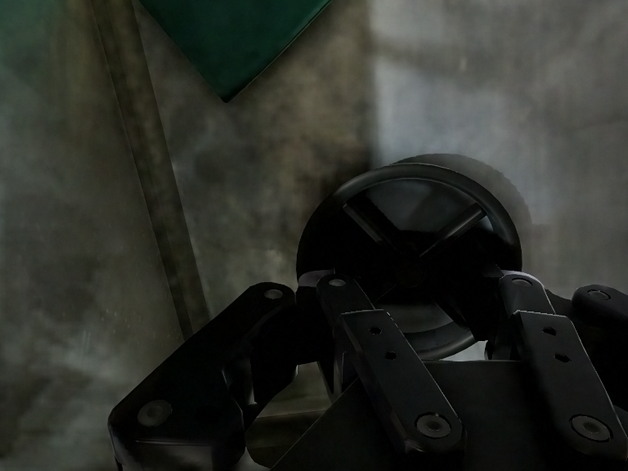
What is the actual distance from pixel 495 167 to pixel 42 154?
15.2cm

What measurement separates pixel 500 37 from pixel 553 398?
12.9 cm

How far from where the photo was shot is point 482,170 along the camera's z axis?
0.17 metres

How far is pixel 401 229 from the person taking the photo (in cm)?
17.3

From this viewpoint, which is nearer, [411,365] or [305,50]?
[411,365]

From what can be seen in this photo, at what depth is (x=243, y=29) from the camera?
140 millimetres

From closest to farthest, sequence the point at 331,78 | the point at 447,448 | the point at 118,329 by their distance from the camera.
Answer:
the point at 447,448 → the point at 118,329 → the point at 331,78

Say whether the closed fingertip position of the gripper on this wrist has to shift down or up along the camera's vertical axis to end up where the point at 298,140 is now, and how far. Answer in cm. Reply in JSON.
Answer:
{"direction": "up", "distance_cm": 4.4}

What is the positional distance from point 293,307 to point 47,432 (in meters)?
0.07

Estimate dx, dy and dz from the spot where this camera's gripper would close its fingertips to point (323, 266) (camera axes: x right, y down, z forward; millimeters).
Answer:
(-29, 4, 4)

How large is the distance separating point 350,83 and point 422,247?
66mm

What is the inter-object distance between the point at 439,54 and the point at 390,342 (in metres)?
0.11

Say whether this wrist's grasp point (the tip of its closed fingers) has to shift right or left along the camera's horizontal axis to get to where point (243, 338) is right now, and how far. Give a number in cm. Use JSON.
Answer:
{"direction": "left", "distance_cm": 4.9}

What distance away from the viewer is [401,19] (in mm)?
155

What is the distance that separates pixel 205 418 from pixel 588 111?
0.17 metres

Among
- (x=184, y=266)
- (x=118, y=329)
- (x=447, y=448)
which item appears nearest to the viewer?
(x=447, y=448)

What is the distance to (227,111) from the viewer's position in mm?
164

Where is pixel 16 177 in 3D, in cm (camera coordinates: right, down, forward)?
(-6.9, -1.4, 10.4)

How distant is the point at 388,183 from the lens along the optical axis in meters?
0.16

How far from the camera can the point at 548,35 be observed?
158 millimetres

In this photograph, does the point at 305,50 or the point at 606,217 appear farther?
the point at 606,217

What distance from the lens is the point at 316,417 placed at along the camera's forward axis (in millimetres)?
215

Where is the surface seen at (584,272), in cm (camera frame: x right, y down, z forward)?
(11.4, 1.6, 18.9)

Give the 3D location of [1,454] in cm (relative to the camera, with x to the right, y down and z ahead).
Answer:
(-6.4, 4.5, 9.2)

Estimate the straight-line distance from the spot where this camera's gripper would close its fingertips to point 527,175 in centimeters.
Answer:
6.0

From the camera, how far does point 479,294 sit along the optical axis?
0.14 meters

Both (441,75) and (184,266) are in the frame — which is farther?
(184,266)
